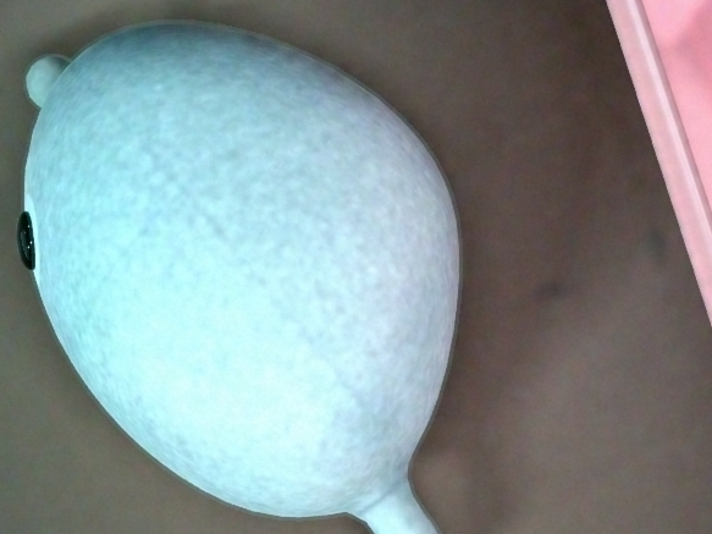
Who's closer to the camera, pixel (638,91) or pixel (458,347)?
Looks like pixel (638,91).
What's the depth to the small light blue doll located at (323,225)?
Estimated at 45.7 centimeters.
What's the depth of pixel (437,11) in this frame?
I'd estimate 53.2 centimeters.
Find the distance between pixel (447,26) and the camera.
About 53.0 centimeters.
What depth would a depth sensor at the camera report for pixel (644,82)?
Somewhere near 39.3 centimeters.
